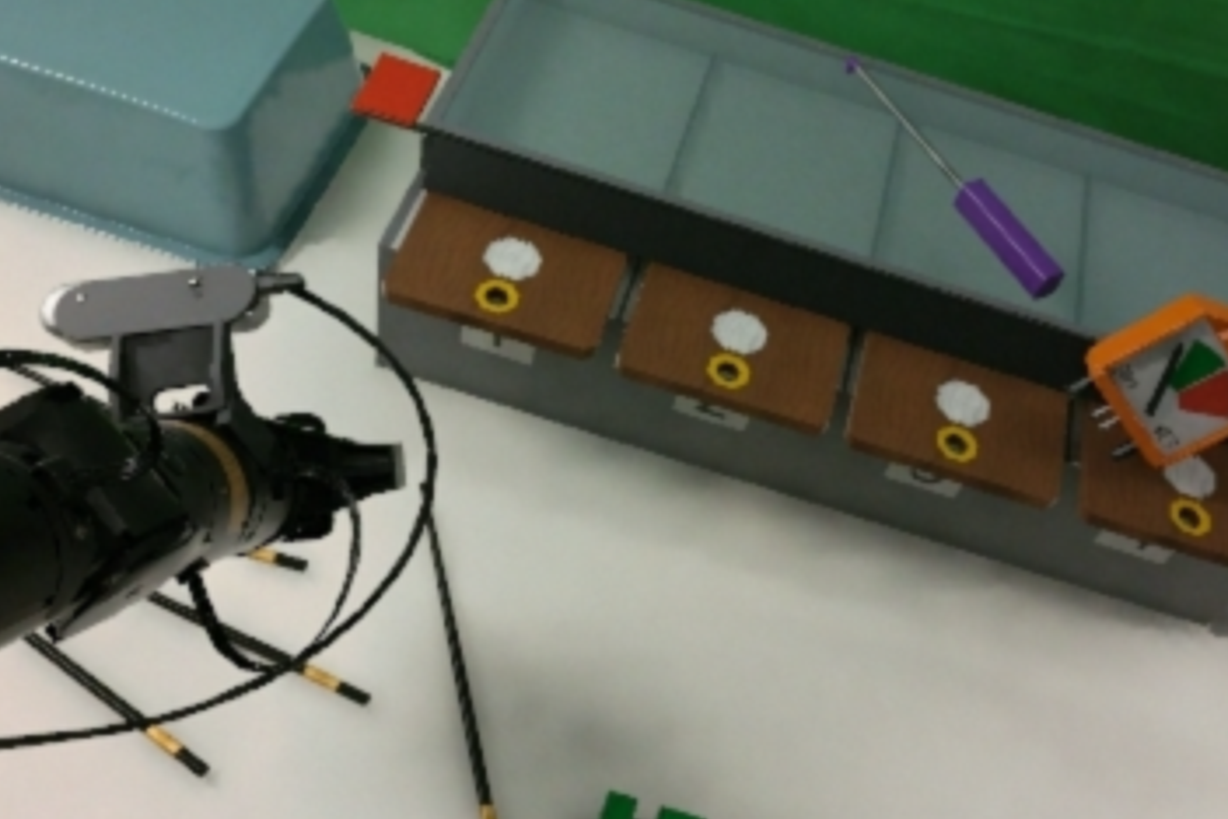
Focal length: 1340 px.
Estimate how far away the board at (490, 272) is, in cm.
73.4
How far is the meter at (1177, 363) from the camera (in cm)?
72.2
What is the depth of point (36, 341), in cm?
79.1
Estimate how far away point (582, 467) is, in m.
0.816
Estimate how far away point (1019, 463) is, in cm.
72.8
